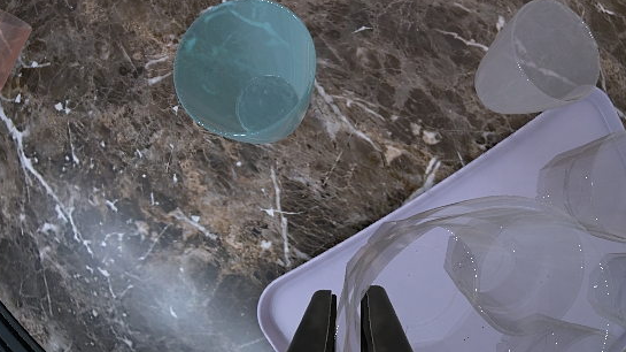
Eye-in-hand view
The TCP must translate sideways to align with the teal green glass at (254, 41), by seven centimetres left.
The frosted clear glass at (540, 45) is located twenty-eight centimetres from the end effector's fingertips.
In the plane normal to the approach direction, the tool must move to align with the pink glass at (7, 36) by thirty-two centimetres left and five centimetres up.
The teal green glass at (254, 41) lies ahead of the gripper tips, along the gripper axis, by nineteen centimetres.
For the fingertips to be even with the pink glass at (7, 36), the arm must advance twenty centimetres.
In the wrist camera frame, the gripper points at the teal green glass at (254, 41) by going up.
